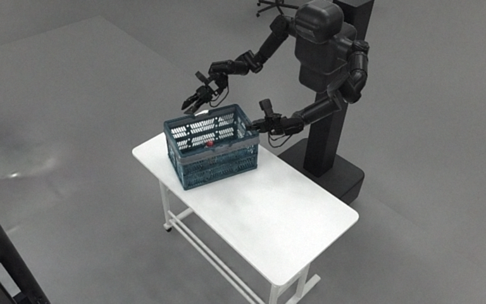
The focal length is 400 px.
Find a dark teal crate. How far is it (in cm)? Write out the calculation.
Position in the image: (200, 170)
Opposite edges: (205, 113), (222, 179)
Size in pixels = sqrt((222 - 205)^2 + (179 - 113)^2) = 68 px
Actual size ≈ 37.6 cm
Distance from the camera = focal length * actual size / size in pixels = 400 * 37.6 / 68 = 221.2 cm
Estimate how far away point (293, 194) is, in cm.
208.5
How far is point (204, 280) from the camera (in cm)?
255.5
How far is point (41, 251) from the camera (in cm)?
268.6
